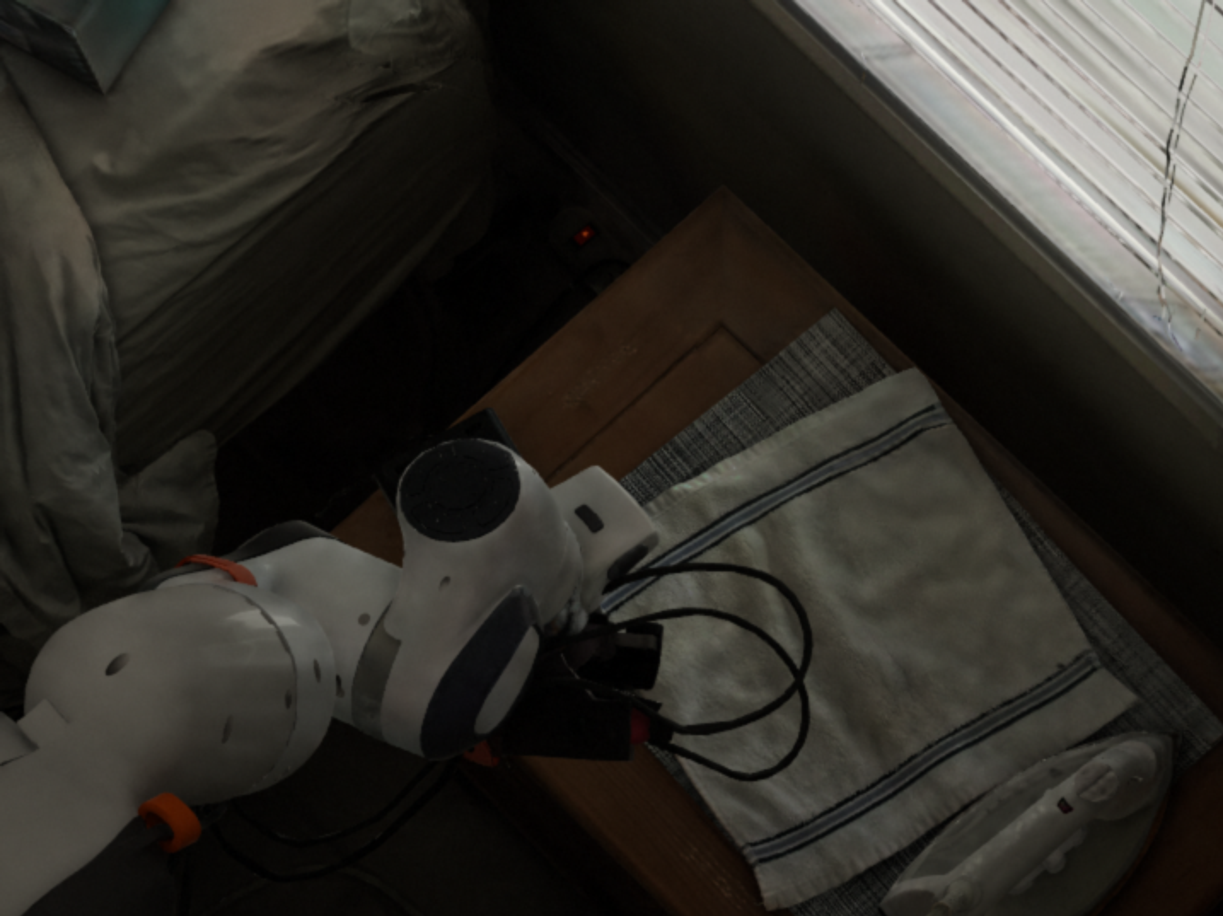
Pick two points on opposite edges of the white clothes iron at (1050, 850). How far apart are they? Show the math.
Real size ≈ 11.6 cm
Edge pixels: (991, 790), (1106, 906)
Size in the image = √((1106 − 991)² + (906 − 790)²) = 163 px
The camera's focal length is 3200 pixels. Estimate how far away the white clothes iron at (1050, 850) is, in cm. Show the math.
Distance = focal length × real size / size in the image = 3200 × 11.6 / 163 = 227.7 cm
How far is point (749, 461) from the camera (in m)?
2.39
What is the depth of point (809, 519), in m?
2.37
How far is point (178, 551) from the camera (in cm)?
255.2
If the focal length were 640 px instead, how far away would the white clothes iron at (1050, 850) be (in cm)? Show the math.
Distance = focal length × real size / size in the image = 640 × 11.6 / 163 = 45.5 cm
